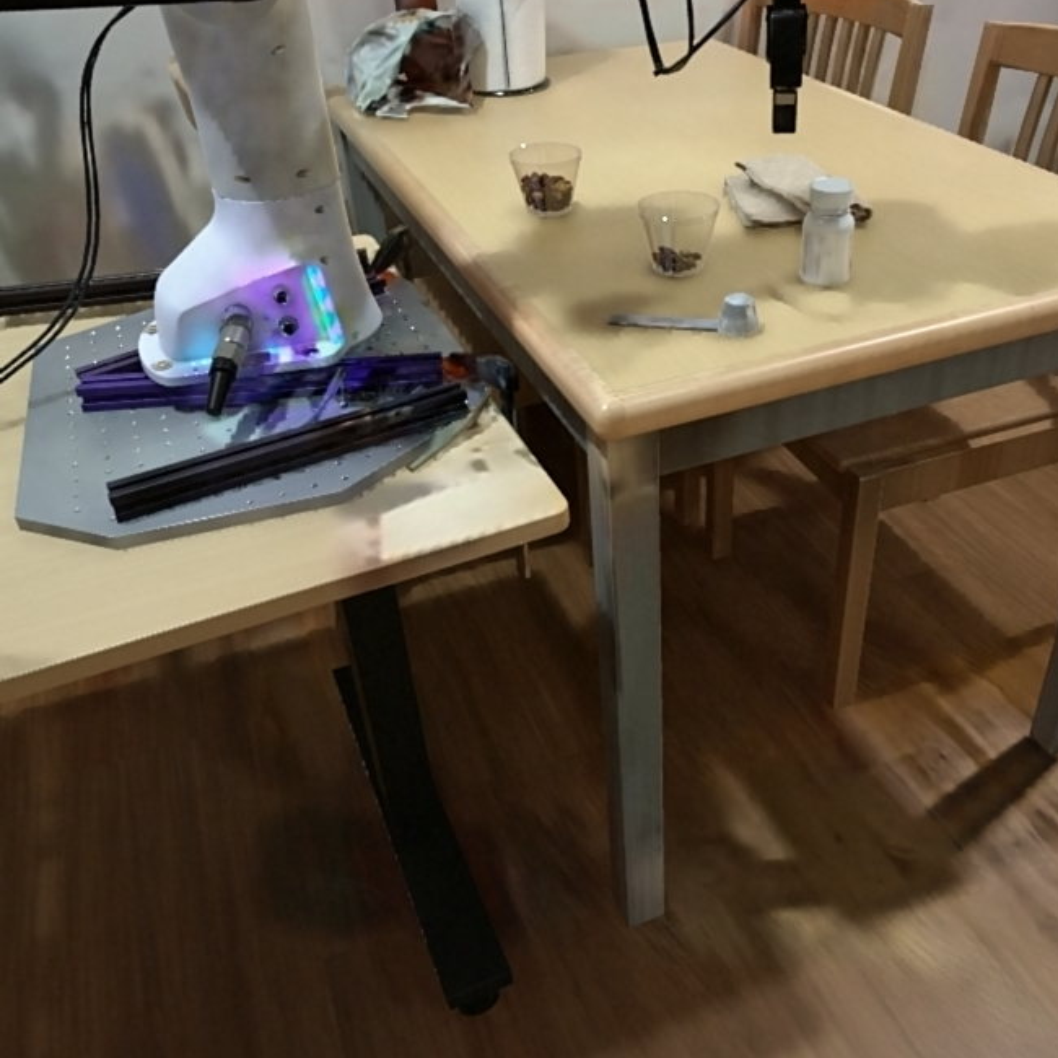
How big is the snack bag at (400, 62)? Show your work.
Actual span ~ 19.4 cm
Opposite edges: (345, 62), (468, 62)
Span in the image = 468 - 345 = 123 px
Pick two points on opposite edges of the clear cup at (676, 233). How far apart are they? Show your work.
Actual span ~ 7.0 cm
Opposite edges: (644, 233), (712, 233)
Span in the image = 712 - 644 = 68 px
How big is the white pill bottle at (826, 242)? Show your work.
Actual span ~ 7.7 cm
Opposite edges: (824, 286), (829, 208)
Span in the image = sqrt((829 - 824)**2 + (286 - 208)**2) = 78 px
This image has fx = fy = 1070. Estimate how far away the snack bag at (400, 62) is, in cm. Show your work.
Distance from the camera = focal length * actual span / span in the image = 1070 * 19.4 / 123 = 168.8 cm
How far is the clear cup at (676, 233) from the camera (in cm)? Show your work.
Distance from the camera = focal length * actual span / span in the image = 1070 * 7.0 / 68 = 110.1 cm
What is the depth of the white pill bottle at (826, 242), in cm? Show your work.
Distance from the camera = focal length * actual span / span in the image = 1070 * 7.7 / 78 = 105.6 cm
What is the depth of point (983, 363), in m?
1.104
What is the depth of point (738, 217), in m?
1.260
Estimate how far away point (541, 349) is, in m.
1.015
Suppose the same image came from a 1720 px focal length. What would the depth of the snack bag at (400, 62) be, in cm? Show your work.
Distance from the camera = focal length * actual span / span in the image = 1720 * 19.4 / 123 = 271.3 cm
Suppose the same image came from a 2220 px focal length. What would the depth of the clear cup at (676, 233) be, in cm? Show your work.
Distance from the camera = focal length * actual span / span in the image = 2220 * 7.0 / 68 = 228.5 cm
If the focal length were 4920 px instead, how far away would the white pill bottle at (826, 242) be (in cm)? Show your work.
Distance from the camera = focal length * actual span / span in the image = 4920 * 7.7 / 78 = 485.7 cm
